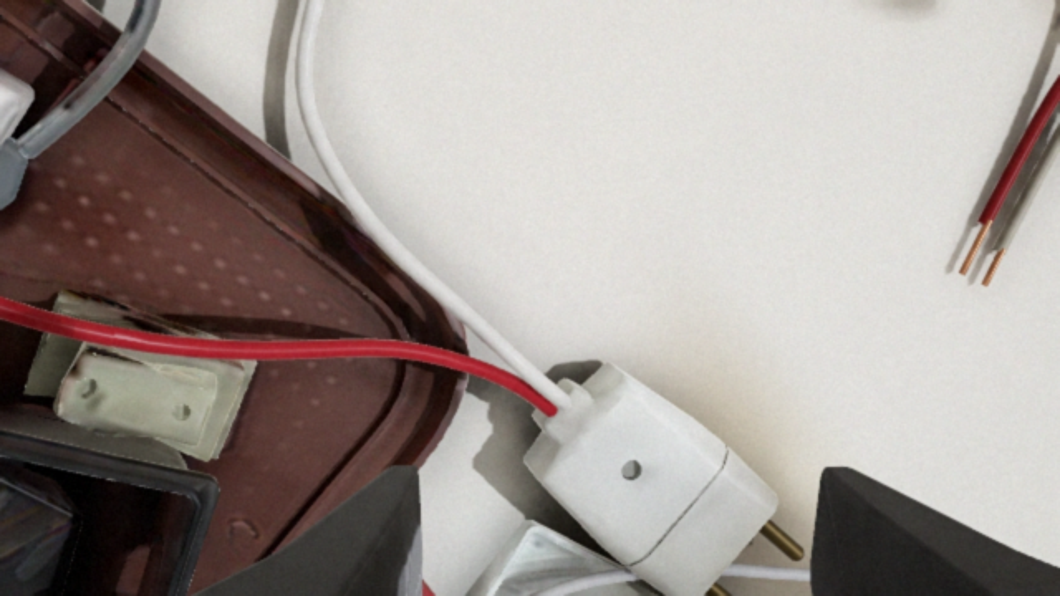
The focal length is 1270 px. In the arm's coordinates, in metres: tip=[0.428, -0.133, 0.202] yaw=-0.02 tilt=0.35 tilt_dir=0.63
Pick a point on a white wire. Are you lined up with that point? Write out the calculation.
White wire: pixel (482, 326)
Going straight down, the gripper lands at: (384, 259)
Offset right in the picture ≈ 0.016 m
Offset up in the picture ≈ -0.012 m
Picture right, in the arm's axes = (cos(yaw), sin(yaw)) = (cos(-0.02), sin(-0.02)) = (1.000, -0.020)
Picture up, in the arm's axes = (-sin(yaw), cos(yaw)) = (0.020, 1.000)
Move = offset right × picture right + offset up × picture up = 0.016 × (1.000, -0.020) + (-0.012) × (0.020, 1.000) = (0.016, -0.012) m
Target = tip + move = (0.428, -0.133) + (0.016, -0.012) = (0.444, -0.145) m
Distance to move = √(0.016² + (-0.012)²) = 0.02000 m
Lined up (within 0.02 m)? 0.02000 ≥ 0.02, so no
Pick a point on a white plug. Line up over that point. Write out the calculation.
White plug: pixel (716, 507)
Going straight down, the gripper lands at: (384, 259)
Offset right in the picture ≈ 0.069 m
Offset up in the picture ≈ -0.058 m
Picture right, in the arm's axes = (cos(yaw), sin(yaw)) = (cos(-0.02), sin(-0.02)) = (1.000, -0.020)
Picture up, in the arm's axes = (-sin(yaw), cos(yaw)) = (0.020, 1.000)
Move = offset right × picture right + offset up × picture up = 0.069 × (1.000, -0.020) + (-0.058) × (0.020, 1.000) = (0.068, -0.059) m
Target = tip + move = (0.428, -0.133) + (0.068, -0.059) = (0.496, -0.192) m
Distance to move = √(0.068² + (-0.059)²) = 0.090 m
Lined up before the move (within 0.02 m)? 0.090 ≥ 0.02, so no
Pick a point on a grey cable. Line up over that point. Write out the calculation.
Grey cable: pixel (90, 98)
Going straight down, the gripper lands at: (384, 259)
Offset right in the picture ≈ -0.054 m
Offset up in the picture ≈ 0.035 m
Picture right, in the arm's axes = (cos(yaw), sin(yaw)) = (cos(-0.02), sin(-0.02)) = (1.000, -0.020)
Picture up, in the arm's axes = (-sin(yaw), cos(yaw)) = (0.020, 1.000)
Move = offset right × picture right + offset up × picture up = -0.054 × (1.000, -0.020) + 0.035 × (0.020, 1.000) = (-0.053, 0.036) m
Target = tip + move = (0.428, -0.133) + (-0.053, 0.036) = (0.375, -0.097) m
Distance to move = √((-0.053)² + 0.036²) = 0.064 m
Lined up before the move (within 0.02 m)? 0.064 ≥ 0.02, so no
